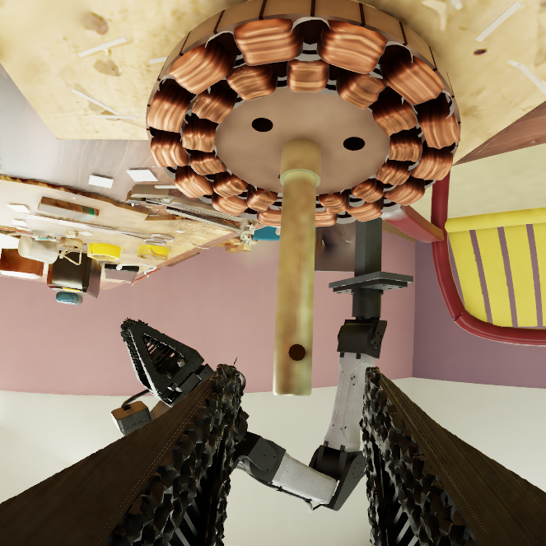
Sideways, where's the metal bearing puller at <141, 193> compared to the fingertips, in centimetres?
left: 13.3

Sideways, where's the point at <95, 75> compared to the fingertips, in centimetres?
left: 9.4

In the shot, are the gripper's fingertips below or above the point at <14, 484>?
above

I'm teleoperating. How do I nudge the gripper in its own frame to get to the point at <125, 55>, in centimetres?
left: 7.3, up: 10.5 and forward: 6.8

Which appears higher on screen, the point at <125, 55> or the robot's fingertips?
the point at <125, 55>

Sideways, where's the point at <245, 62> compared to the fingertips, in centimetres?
left: 1.8

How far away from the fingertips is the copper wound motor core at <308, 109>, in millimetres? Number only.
96

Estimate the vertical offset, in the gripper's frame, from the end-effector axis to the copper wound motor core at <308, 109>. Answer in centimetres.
up: 7.3

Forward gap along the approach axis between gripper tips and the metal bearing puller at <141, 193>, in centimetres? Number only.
18.5

